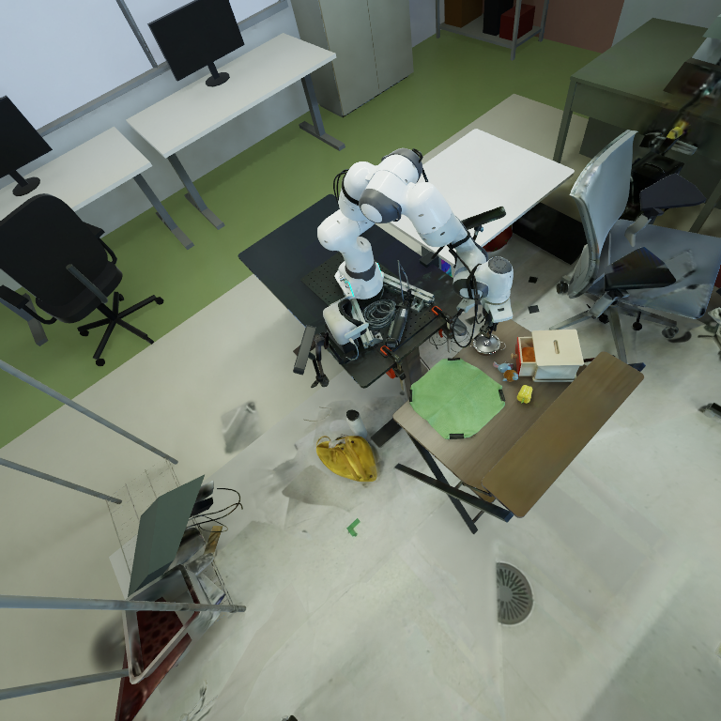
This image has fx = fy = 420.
1. The wooden box located at (559,359): less than 1 m from camera?
Options: No | Yes
No
2. does the green cloth located at (449,405) sit further than 4 m away from the lens
Options: No | Yes
No
3. the depth at pixel (630,719)?
Options: 0.73 m | 1.52 m | 3.15 m
1.52 m
4. How far away from the viewer does pixel (660,650) sit?
Options: 1.60 m | 1.13 m
1.60 m
